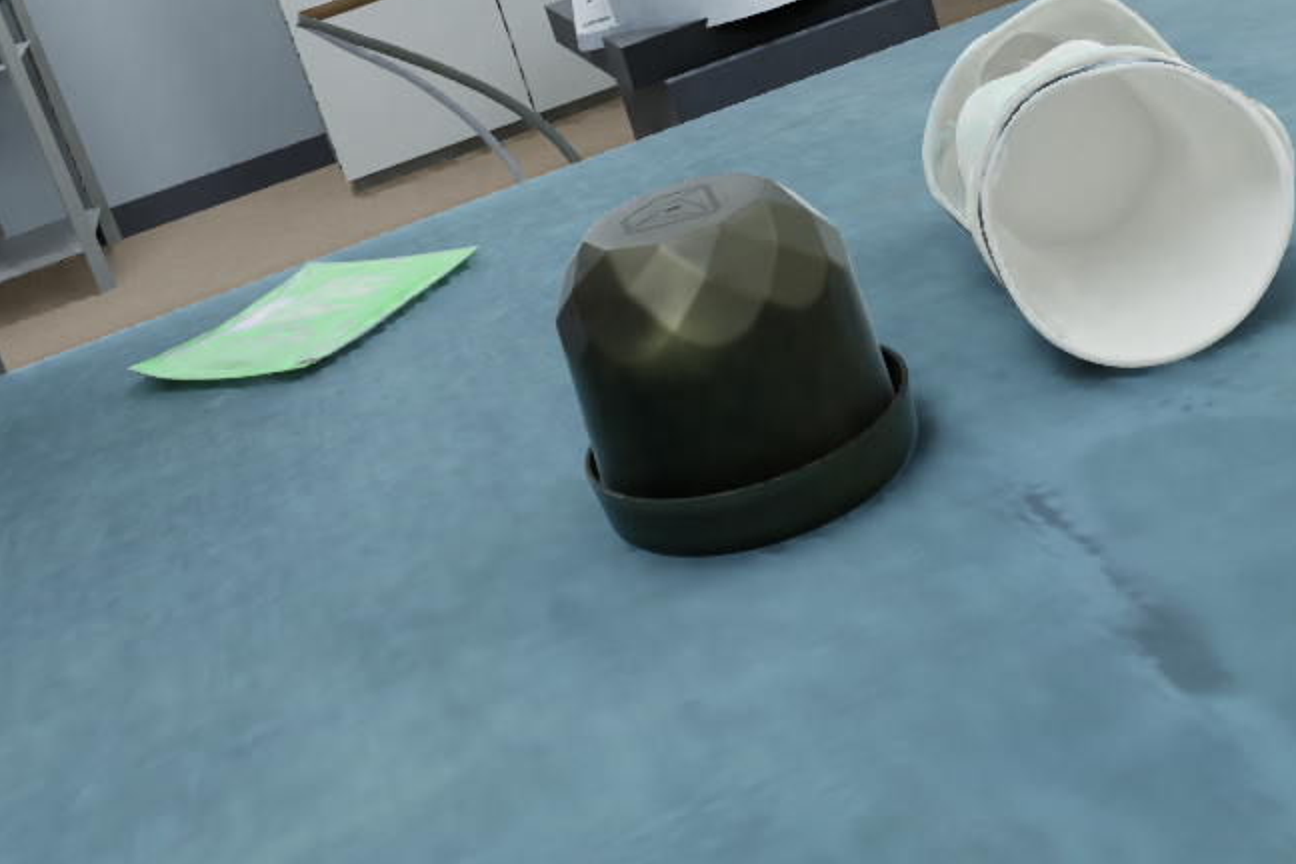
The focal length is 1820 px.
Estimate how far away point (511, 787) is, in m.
0.353
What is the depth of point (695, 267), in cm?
40.6
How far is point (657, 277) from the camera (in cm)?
40.7
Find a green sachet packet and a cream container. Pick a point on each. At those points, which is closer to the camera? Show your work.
Green sachet packet: pixel (355, 305), depth: about 67.4 cm
Cream container: pixel (1115, 219), depth: about 52.0 cm
Comparison: 52.0 < 67.4
Closer: cream container
